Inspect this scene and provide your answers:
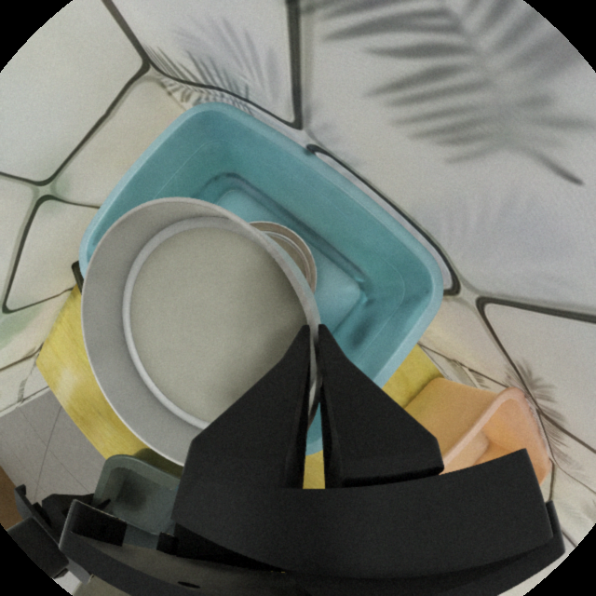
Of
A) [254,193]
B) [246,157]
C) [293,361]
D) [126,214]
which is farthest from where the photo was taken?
[254,193]

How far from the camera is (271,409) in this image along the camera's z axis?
0.053 metres

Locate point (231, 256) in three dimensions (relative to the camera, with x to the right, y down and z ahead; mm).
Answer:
(-36, -23, 136)

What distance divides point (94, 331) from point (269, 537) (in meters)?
0.165

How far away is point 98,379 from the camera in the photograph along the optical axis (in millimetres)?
126

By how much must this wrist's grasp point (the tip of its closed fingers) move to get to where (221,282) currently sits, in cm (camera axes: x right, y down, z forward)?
(-5.0, -2.5, 2.6)

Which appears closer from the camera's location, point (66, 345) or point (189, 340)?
point (189, 340)

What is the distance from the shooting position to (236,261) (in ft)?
0.447

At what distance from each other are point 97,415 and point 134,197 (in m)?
0.433

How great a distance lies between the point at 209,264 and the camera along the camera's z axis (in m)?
0.140

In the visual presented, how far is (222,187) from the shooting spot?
1.148ft

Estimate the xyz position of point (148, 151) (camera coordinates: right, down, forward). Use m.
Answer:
(-0.149, -0.146, 0.197)

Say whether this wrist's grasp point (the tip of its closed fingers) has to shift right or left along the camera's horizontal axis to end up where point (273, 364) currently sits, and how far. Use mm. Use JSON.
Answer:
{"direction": "left", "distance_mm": 21}

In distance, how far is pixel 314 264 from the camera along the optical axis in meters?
0.329

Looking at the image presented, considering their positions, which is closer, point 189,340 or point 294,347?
point 294,347

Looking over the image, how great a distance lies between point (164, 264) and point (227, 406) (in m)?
0.099

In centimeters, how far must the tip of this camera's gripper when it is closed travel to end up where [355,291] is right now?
27.4

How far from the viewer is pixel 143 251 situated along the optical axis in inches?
5.66

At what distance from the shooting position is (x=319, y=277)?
14.69 inches

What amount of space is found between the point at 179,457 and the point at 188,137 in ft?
0.954

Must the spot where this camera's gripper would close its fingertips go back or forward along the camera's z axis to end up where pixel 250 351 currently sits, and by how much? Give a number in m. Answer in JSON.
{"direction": "forward", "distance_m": 0.029}

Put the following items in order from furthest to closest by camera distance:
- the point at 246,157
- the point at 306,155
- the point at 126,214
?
the point at 246,157 > the point at 306,155 > the point at 126,214

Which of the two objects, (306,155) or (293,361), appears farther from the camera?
(306,155)

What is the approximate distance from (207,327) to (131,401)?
3.18 inches

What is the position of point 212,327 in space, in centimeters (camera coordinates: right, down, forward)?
(-5.0, 1.7, 14.6)

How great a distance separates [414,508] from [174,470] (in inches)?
10.18

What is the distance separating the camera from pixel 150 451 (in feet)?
0.664
